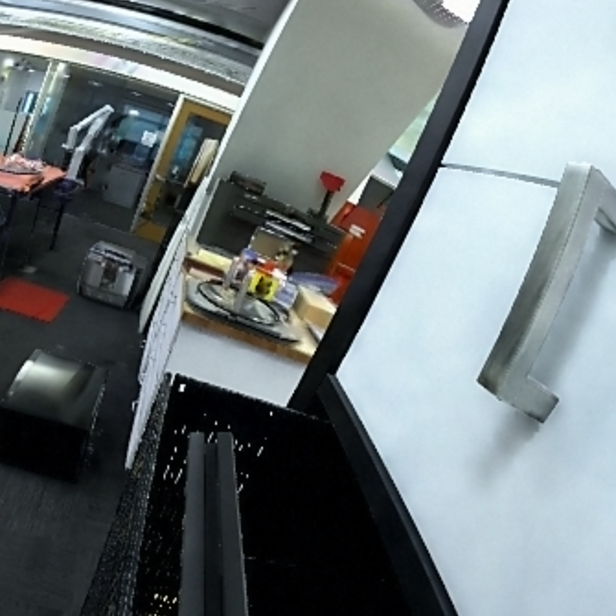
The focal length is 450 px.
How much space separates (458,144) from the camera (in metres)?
0.272

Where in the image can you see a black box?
(37, 422)

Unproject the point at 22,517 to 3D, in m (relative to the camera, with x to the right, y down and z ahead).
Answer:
(-1.029, 0.736, 1.257)

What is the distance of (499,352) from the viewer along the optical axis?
0.473 ft

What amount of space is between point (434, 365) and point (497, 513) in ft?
0.289

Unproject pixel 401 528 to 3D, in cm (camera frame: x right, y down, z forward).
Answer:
(4.6, 9.7, 18.3)

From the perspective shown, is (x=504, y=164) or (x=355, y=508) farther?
(x=355, y=508)

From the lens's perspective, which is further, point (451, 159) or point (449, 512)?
point (451, 159)

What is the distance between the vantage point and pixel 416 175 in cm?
30.2

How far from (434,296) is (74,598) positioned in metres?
1.487

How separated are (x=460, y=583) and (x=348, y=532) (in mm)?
257

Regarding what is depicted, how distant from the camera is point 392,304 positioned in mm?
284

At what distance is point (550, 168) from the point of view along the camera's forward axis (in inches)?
7.47

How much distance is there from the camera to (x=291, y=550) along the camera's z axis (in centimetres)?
37.1

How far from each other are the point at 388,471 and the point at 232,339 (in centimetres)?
140.4

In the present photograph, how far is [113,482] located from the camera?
1678 mm

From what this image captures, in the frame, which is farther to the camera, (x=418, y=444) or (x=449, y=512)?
(x=418, y=444)

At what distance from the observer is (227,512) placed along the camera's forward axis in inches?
7.04
